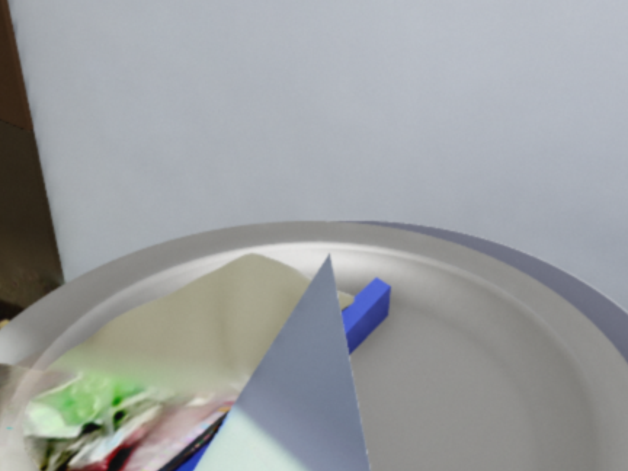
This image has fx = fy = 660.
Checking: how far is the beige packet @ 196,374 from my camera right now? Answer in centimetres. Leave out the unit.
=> 24.2
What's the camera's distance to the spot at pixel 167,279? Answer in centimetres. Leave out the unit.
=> 30.0
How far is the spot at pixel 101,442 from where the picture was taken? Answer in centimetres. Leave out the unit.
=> 22.4
